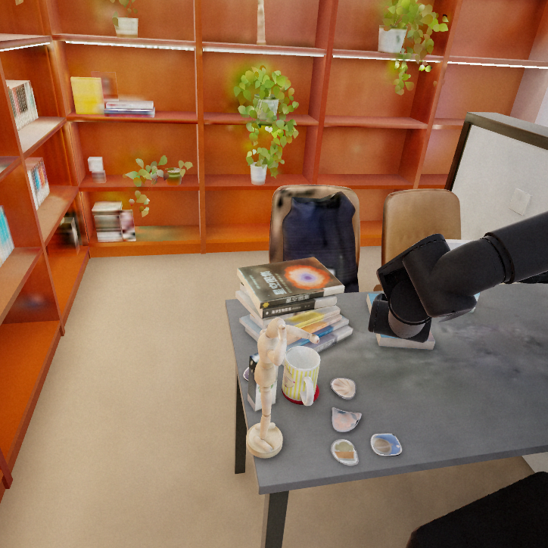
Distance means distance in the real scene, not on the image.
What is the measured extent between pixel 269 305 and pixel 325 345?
205 mm

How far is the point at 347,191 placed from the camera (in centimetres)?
184.2

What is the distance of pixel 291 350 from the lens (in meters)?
0.954

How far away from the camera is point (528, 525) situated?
4.058ft

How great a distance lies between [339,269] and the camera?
173.2 centimetres

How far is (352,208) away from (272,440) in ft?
3.799

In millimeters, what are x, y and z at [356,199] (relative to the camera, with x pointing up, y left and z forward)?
(324, -358, 1839)

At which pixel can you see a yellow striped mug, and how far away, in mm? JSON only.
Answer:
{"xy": [297, 375], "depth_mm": 908}

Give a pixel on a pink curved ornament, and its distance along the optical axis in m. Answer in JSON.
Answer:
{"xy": [346, 421], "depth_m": 0.901}

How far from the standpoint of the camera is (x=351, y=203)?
1762 mm

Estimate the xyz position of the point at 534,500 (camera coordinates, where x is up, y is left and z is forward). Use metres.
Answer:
(-0.693, -0.797, 1.305)

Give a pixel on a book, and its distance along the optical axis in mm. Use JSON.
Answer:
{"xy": [289, 307], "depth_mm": 1037}

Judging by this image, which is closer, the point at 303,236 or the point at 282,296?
the point at 282,296

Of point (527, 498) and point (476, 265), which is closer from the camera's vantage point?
point (476, 265)

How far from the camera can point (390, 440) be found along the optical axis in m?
0.872

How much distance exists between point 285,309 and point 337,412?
0.876 ft

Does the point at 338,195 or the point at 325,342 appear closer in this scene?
the point at 325,342

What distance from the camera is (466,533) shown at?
1207 millimetres

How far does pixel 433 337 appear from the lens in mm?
1138

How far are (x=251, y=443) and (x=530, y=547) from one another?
3.079 feet

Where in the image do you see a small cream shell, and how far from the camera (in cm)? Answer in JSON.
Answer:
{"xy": [344, 387], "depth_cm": 99.2}
